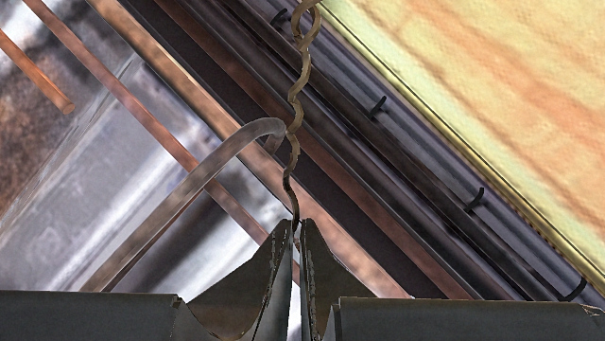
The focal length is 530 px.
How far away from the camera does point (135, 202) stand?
0.765ft

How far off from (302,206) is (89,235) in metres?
0.100

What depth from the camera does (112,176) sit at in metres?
0.234

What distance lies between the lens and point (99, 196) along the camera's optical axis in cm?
23.6

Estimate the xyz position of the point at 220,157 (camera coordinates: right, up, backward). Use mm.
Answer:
(-30, 5, -192)

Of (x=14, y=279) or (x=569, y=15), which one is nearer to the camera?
(x=569, y=15)

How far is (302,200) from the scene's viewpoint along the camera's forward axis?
213 millimetres

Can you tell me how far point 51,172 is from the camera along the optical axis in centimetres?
24.7

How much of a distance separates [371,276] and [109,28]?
19.3cm

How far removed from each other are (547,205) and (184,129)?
0.506 feet

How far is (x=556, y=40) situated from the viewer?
10.9 cm

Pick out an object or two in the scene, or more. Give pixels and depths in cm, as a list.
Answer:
- dark wire tie (314, 11): 11.4 cm

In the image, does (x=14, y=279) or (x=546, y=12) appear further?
(x=14, y=279)

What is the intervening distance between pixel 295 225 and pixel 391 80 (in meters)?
0.051

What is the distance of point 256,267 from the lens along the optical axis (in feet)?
0.342

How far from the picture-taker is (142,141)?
0.754 feet

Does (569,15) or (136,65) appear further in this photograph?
(136,65)

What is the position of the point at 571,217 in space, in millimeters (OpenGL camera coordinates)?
(56, -10, -110)
